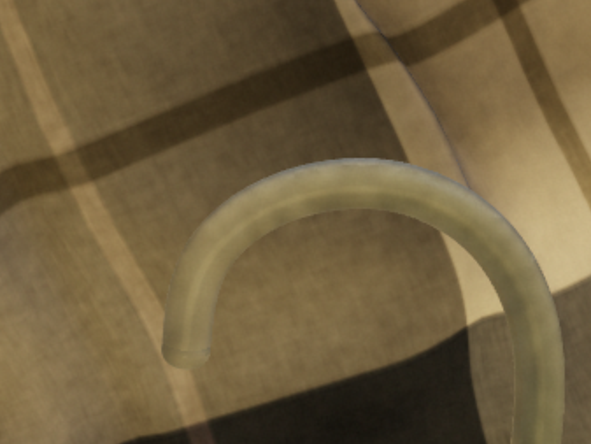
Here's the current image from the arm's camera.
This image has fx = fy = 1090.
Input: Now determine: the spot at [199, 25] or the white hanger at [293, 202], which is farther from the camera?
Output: The spot at [199, 25]
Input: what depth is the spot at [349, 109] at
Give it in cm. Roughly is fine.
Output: About 27 centimetres
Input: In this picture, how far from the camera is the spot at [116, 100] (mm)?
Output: About 258 millimetres
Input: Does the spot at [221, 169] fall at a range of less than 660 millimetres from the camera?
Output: Yes
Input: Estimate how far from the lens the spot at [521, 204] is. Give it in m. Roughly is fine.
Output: About 0.29 metres
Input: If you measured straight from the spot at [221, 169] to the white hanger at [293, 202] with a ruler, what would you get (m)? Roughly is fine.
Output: About 0.13 metres
